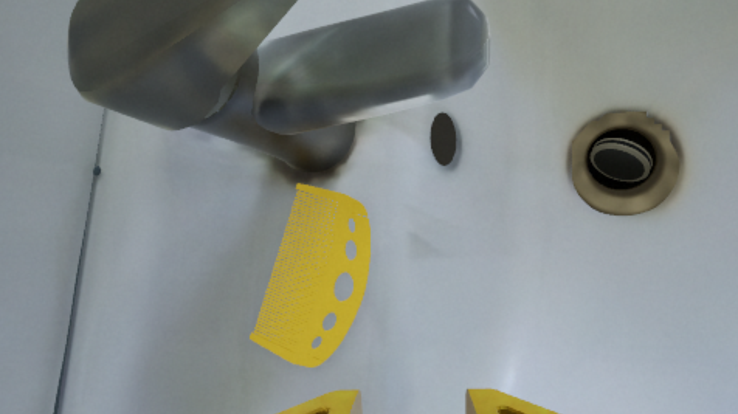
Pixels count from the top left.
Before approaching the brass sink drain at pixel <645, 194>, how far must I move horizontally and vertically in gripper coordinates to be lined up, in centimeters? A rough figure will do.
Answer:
right by 15; down by 5
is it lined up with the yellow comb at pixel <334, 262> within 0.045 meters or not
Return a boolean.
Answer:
false
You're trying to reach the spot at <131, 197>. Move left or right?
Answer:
left
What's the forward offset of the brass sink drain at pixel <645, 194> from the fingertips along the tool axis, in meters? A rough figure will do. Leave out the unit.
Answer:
0.21
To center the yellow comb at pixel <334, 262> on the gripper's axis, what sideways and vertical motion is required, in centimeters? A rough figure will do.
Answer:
left by 4; down by 5
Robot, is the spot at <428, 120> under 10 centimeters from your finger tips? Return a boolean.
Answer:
false
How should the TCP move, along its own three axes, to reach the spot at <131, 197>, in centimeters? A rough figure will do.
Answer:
left by 13; down by 2; forward by 14
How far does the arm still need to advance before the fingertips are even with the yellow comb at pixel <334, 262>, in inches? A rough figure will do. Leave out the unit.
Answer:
6
